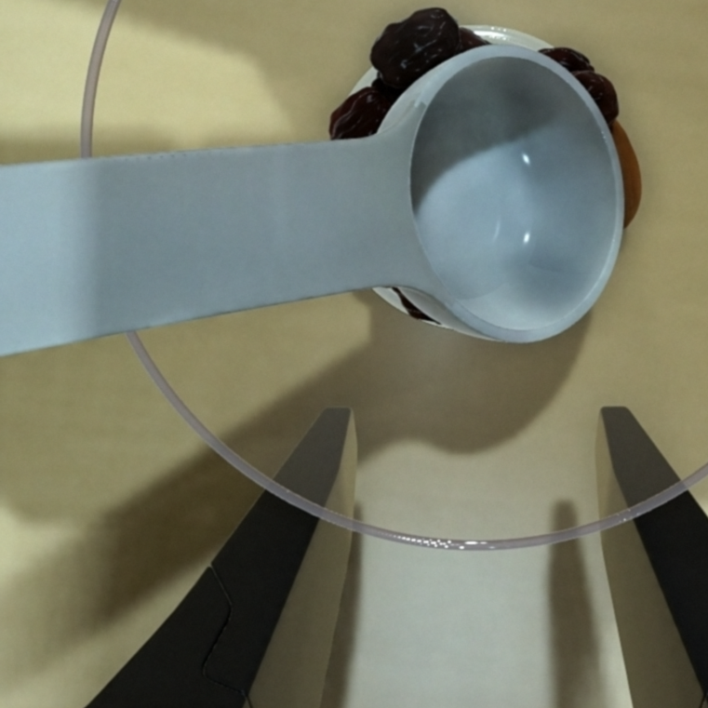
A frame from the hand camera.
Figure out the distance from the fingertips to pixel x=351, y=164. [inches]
1.8in
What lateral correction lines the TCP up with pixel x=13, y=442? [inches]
left by 3.5in
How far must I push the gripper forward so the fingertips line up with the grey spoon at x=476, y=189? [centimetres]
3.5cm
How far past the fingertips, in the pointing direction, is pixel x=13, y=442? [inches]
0.9in
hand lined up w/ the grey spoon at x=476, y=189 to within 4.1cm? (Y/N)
Y
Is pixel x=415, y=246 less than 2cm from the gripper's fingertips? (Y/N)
N
